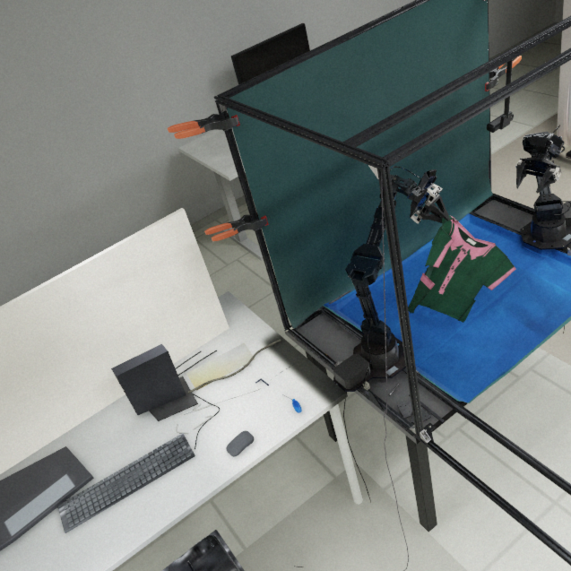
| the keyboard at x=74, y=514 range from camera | 2.05 m |
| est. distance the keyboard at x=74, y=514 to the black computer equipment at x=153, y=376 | 0.52 m |
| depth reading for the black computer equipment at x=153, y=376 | 2.21 m |
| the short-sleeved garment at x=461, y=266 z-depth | 2.09 m |
